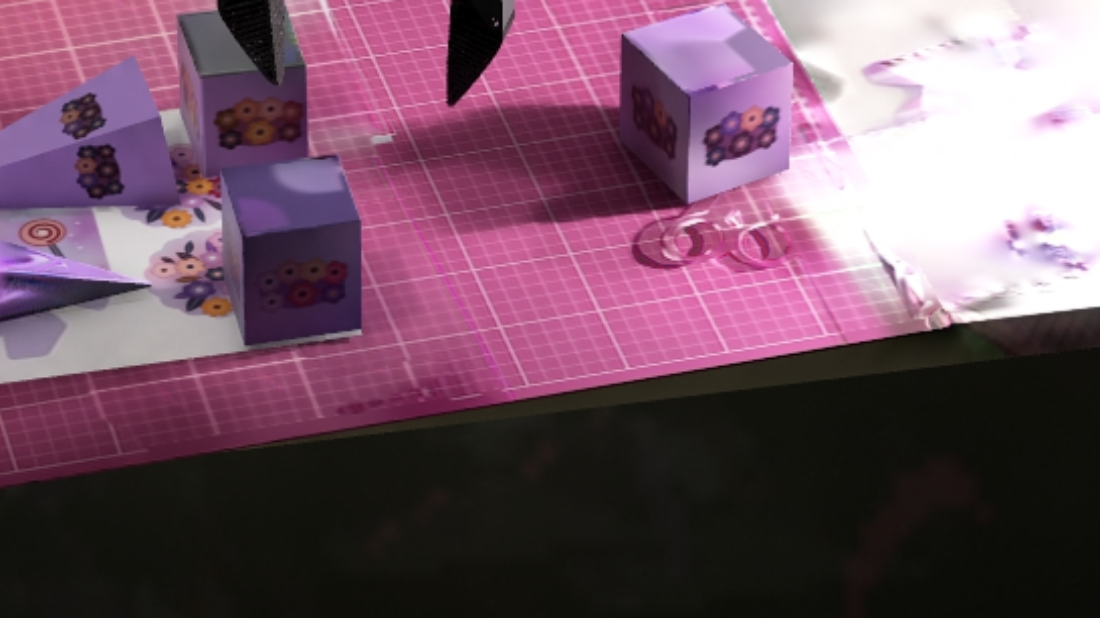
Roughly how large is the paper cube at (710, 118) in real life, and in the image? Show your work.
Real span ≈ 9.1 cm
Opposite edges: (680, 16), (732, 189)
Span in pixels = √((732 - 680)² + (189 - 16)²) = 181 px
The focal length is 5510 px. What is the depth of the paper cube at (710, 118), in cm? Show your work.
Distance from the camera = focal length × real span / span in pixels = 5510 × 9.1 / 181 = 277.0 cm
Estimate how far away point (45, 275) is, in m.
2.662
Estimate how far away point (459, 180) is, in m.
2.763
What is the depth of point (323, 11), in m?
2.891
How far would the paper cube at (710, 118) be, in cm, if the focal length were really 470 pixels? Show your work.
Distance from the camera = focal length × real span / span in pixels = 470 × 9.1 / 181 = 23.6 cm
